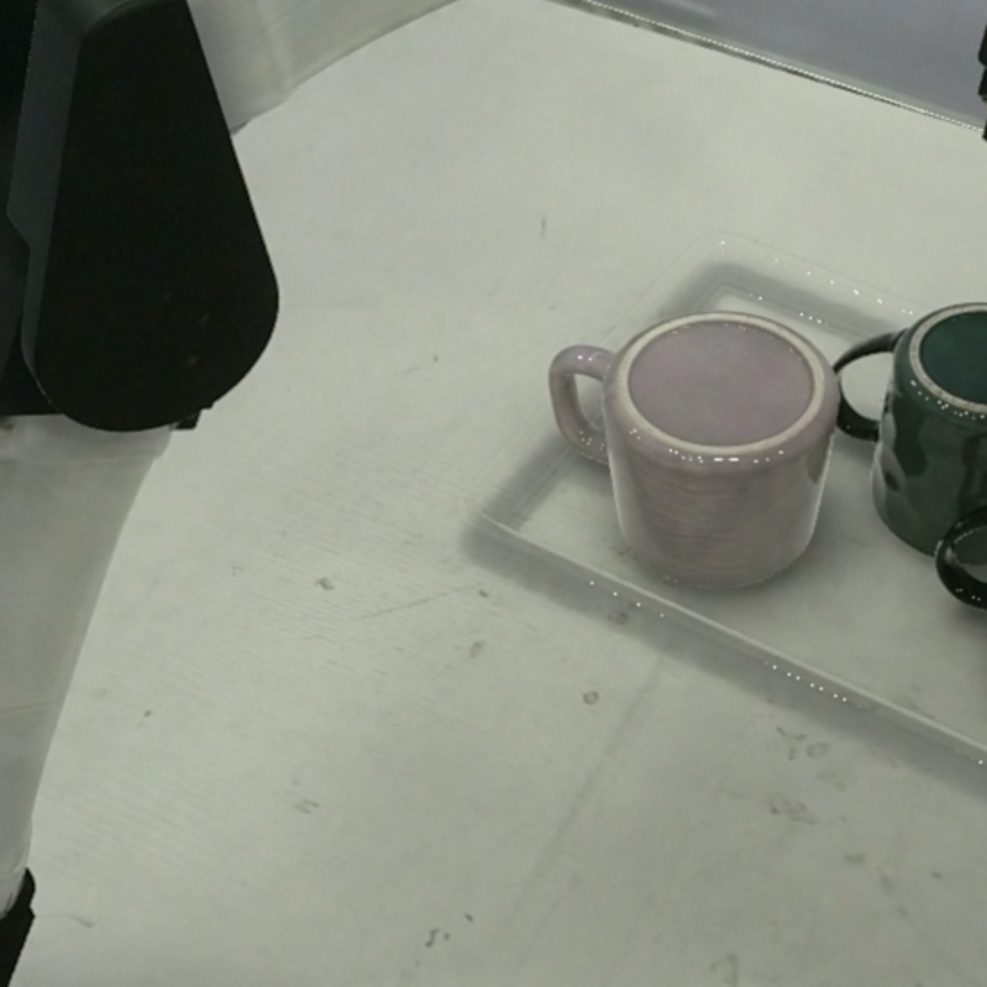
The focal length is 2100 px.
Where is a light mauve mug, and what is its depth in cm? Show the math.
Pixel: (728, 455)
Edge pixels: (672, 317), (748, 583)
Span in the image = sqrt((748 - 672)^2 + (583 - 317)^2) = 277 px
Real span: about 12.5 cm
Depth = focal length * real span / span in the image = 2100 * 12.5 / 277 = 94.8 cm
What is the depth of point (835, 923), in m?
0.83
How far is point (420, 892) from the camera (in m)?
0.84
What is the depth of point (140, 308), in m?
0.51
